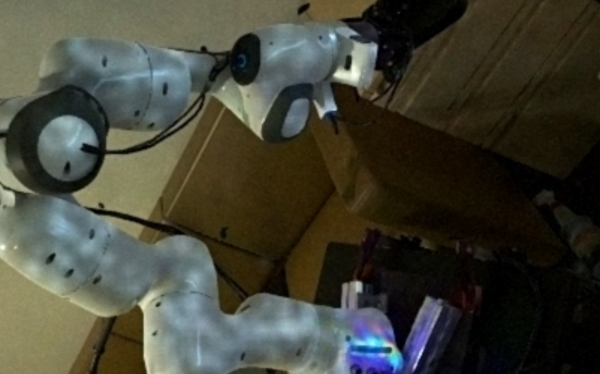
The direct distance between the black tray at (x=431, y=3) and the surface at (x=96, y=169) works out to 71 cm.
Of the two, the black tray at (x=431, y=3) and the spray bottle at (x=582, y=243), the one nearest the camera is the black tray.
Between the surface at (x=407, y=247) and the spray bottle at (x=582, y=243), the distance is 64 cm.
